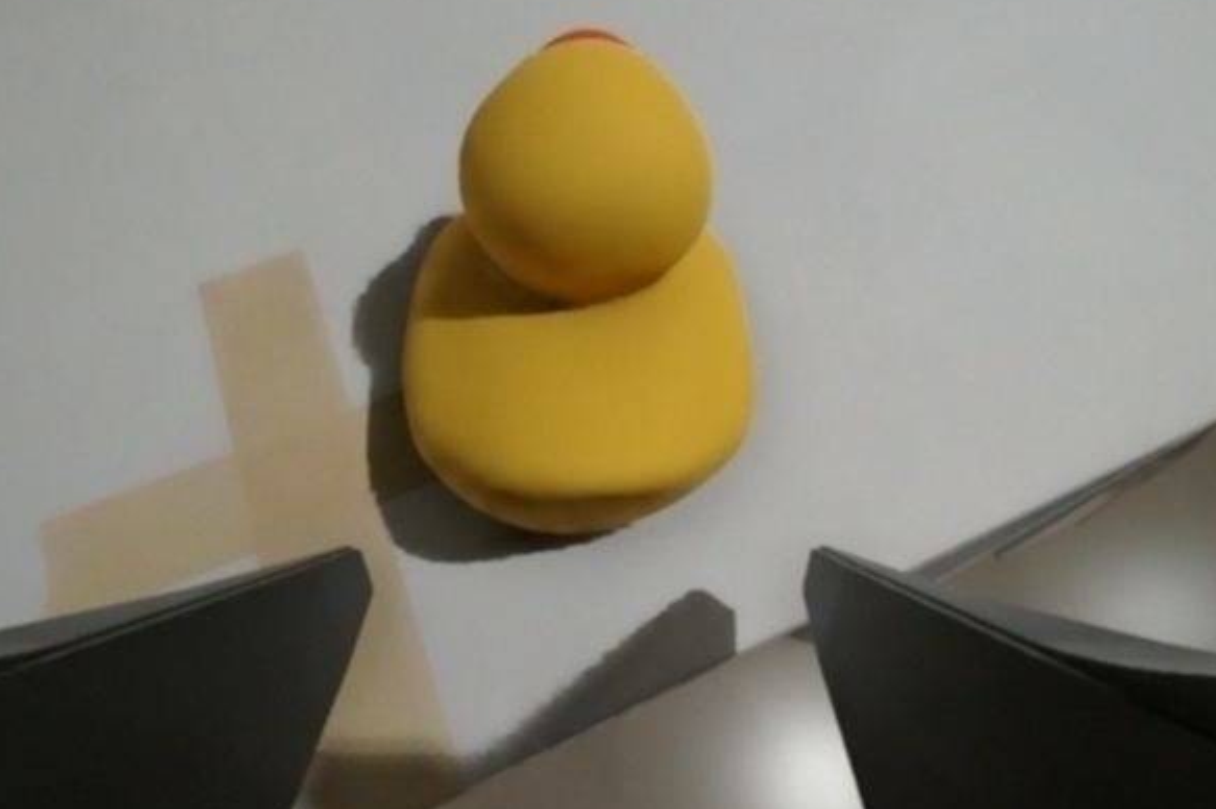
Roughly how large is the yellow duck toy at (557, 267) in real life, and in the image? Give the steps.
Actual size ≈ 7.8 cm
Endpoints: (517, 66), (609, 527)
Size in pixels = √((609 − 517)² + (527 − 66)²) = 470 px
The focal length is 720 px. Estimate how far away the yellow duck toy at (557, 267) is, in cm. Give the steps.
Distance from the camera = focal length × actual size / size in pixels = 720 × 7.8 / 470 = 11.9 cm
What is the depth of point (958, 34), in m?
0.24
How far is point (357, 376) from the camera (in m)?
0.16
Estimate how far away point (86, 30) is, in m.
0.21
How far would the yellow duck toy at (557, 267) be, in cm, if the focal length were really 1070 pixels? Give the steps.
Distance from the camera = focal length × actual size / size in pixels = 1070 × 7.8 / 470 = 17.8 cm
